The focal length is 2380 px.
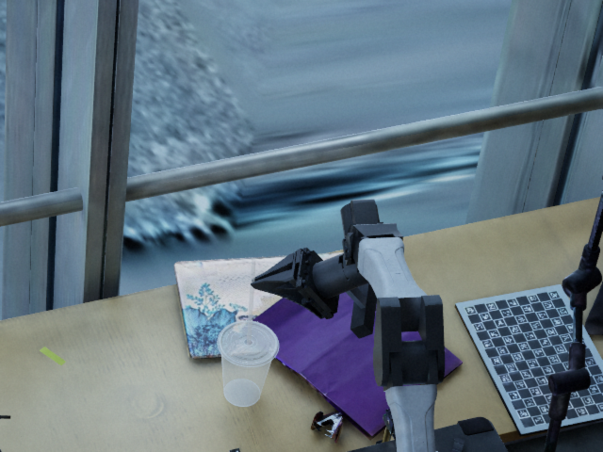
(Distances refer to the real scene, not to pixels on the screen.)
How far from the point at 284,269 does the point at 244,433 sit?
31.3cm

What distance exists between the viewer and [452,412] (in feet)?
12.719

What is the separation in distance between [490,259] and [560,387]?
0.691 m

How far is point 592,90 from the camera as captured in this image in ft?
13.782

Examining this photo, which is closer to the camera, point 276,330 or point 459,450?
point 459,450

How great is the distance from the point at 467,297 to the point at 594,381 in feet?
0.891

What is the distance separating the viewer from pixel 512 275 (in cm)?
411.3

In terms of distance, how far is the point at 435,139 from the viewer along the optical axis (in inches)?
161.62

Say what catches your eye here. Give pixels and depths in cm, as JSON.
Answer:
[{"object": "small metal clip", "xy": [326, 420], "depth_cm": 381.1}, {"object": "clear plastic cup", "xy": [236, 383], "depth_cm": 379.4}]

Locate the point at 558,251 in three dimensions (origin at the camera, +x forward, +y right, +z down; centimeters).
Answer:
(416.5, 44.8, 4.5)

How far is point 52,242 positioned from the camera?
4.164 m

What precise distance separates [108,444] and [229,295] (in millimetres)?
373

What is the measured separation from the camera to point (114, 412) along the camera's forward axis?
3.806m

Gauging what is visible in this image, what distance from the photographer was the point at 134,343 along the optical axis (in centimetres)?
391.5

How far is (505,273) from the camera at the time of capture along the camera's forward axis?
13.498 feet

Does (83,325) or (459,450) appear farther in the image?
(83,325)

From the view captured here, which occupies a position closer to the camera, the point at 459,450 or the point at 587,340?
the point at 459,450

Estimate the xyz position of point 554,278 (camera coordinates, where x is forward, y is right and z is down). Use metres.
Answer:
(4.118, 0.437, 0.090)
